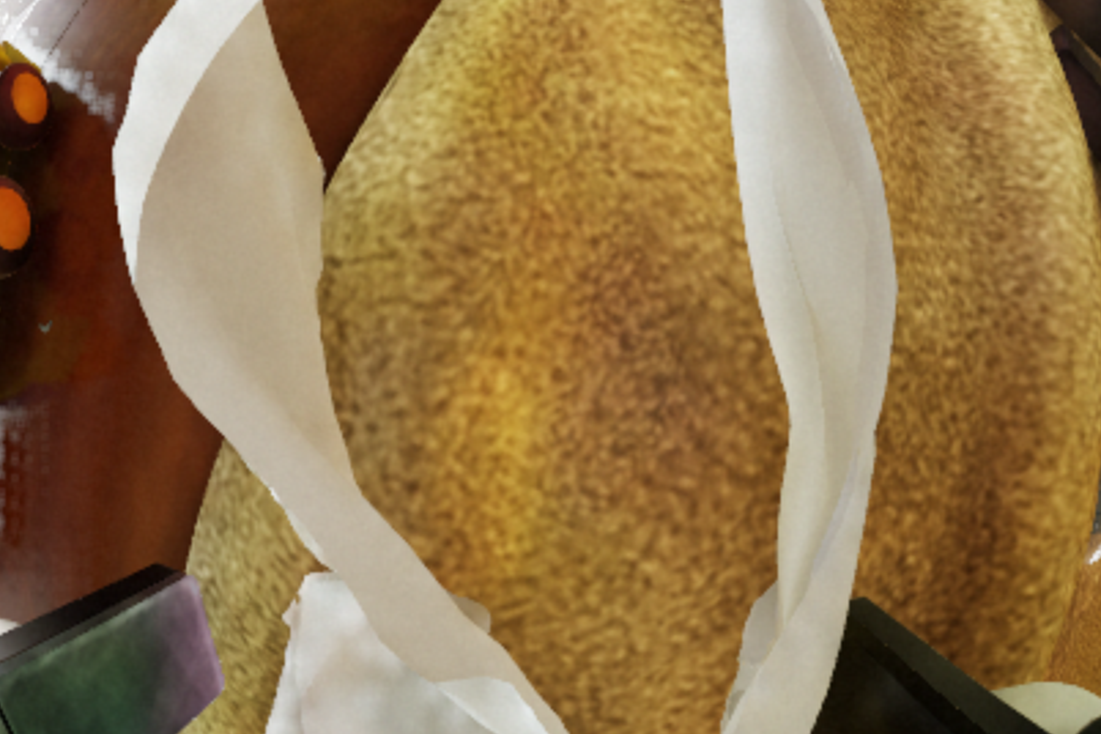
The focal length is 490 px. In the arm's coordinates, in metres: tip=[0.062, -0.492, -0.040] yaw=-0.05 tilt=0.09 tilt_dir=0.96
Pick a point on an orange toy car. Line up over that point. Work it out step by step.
Orange toy car: pixel (34, 116)
Where the gripper would land: (501, 611)
Offset right in the picture: about -0.154 m
Offset up in the picture: about 0.108 m
Picture right, in the arm's axes = (cos(yaw), sin(yaw)) = (cos(-0.05), sin(-0.05)) = (0.999, -0.050)
Picture up, in the arm's axes = (-sin(yaw), cos(yaw)) = (0.050, 0.999)
Move = offset right * picture right + offset up * picture up = -0.154 * (0.999, -0.050) + 0.108 * (0.050, 0.999) = (-0.148, 0.116) m
Goal = tip + move = (0.062, -0.492) + (-0.148, 0.116) = (-0.086, -0.376) m
Length of the move = sqrt((-0.148)^2 + 0.116^2) = 0.188 m
Lined up before moving (within 0.02 m)? 0.188 >= 0.02, so no
